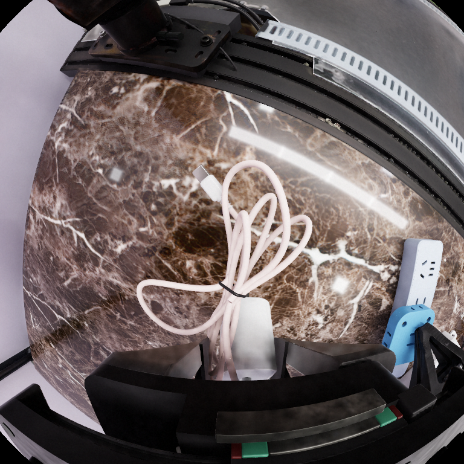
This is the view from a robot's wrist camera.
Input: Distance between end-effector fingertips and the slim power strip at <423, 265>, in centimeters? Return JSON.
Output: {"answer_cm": 19.0}
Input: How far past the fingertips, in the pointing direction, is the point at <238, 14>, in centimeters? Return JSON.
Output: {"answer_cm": 2.7}
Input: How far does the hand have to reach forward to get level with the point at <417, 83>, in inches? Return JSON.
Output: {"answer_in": 1.0}
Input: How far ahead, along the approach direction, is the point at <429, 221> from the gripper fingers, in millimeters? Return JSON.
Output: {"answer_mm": 54}
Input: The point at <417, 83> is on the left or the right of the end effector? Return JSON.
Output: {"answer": "right"}
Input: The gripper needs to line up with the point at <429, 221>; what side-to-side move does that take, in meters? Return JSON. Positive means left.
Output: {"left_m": -0.219}
